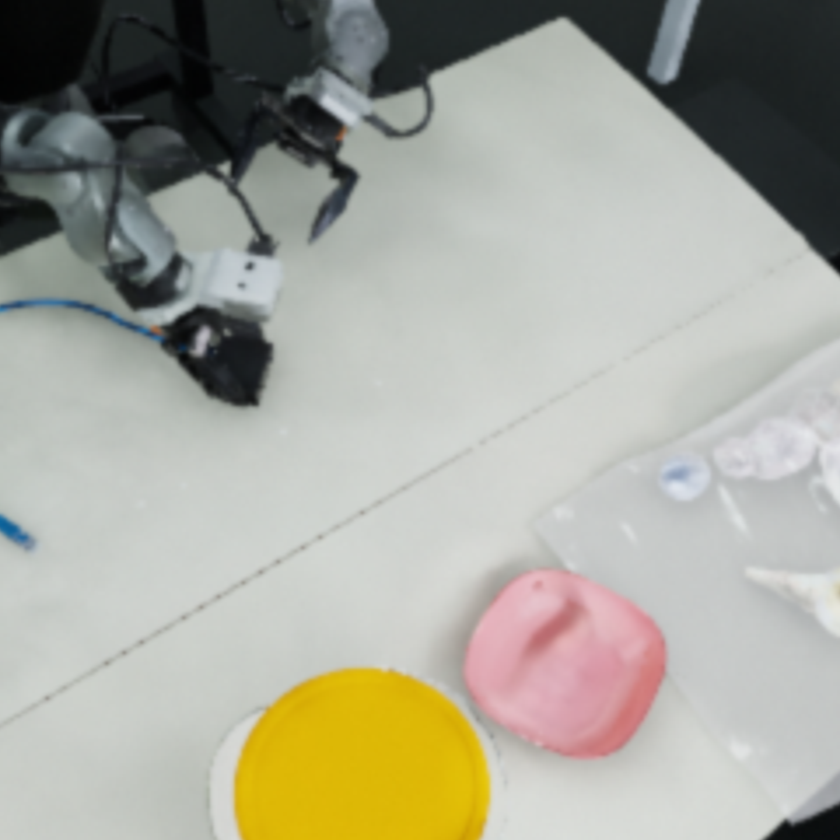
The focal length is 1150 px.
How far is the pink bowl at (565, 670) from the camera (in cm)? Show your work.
Real size: about 14.3 cm
Opposite edges: (479, 620), (650, 705)
Size in pixels = sqrt((650 - 479)^2 + (705 - 620)^2) = 191 px
Depth = focal length * real size / size in pixels = 1150 * 14.3 / 191 = 86.1 cm
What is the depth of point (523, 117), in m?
1.187
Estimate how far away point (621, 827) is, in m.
0.844
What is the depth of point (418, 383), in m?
1.013
